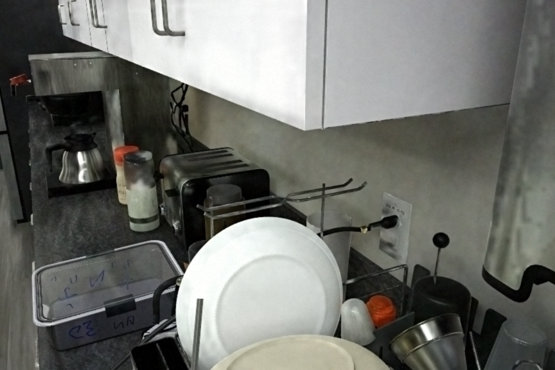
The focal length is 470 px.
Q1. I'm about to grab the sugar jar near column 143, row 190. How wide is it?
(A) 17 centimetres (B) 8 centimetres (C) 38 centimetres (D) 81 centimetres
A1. B

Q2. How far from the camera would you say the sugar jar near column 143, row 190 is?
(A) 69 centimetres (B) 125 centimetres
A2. B

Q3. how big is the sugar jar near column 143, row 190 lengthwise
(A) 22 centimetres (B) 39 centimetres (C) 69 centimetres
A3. A

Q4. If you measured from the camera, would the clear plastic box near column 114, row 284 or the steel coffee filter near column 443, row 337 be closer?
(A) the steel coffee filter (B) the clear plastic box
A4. A

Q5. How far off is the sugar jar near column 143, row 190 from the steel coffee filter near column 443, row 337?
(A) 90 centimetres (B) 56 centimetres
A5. A

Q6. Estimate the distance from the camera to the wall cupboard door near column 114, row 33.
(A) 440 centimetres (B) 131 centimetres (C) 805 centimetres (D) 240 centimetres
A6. B

